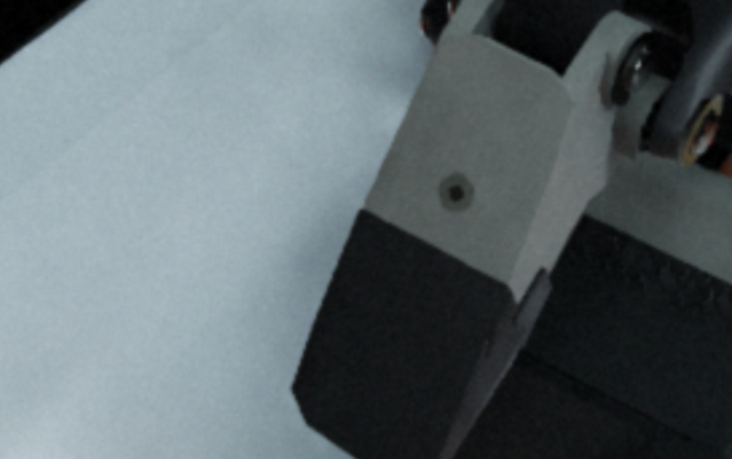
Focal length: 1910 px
Question: Depth of the point at (685, 103) from the viewer?
A. 10 centimetres
B. 22 centimetres
Answer: B. 22 centimetres

Question: please estimate depth for the point at (618, 264)
A. 42 centimetres
B. 27 centimetres
Answer: B. 27 centimetres

Question: How much distance separates the camera from the point at (312, 390)?
A. 10 centimetres
B. 5 centimetres
C. 23 centimetres
D. 49 centimetres
Answer: C. 23 centimetres

Question: Tell me: the point at (703, 183) or the point at (433, 122), which is nearer the camera?
A. the point at (433, 122)
B. the point at (703, 183)
Answer: A. the point at (433, 122)

Question: If I'm looking through this camera, how far away is the point at (483, 36)?
A. 22 centimetres
B. 46 centimetres
C. 95 centimetres
D. 199 centimetres
Answer: A. 22 centimetres

Question: distance from camera to the point at (513, 248)?
A. 13 centimetres
B. 21 centimetres
C. 7 centimetres
Answer: B. 21 centimetres

Question: Compute the norm of the vector from the point at (312, 390) to the point at (703, 183).
A. 14 centimetres
B. 7 centimetres
C. 29 centimetres
Answer: B. 7 centimetres

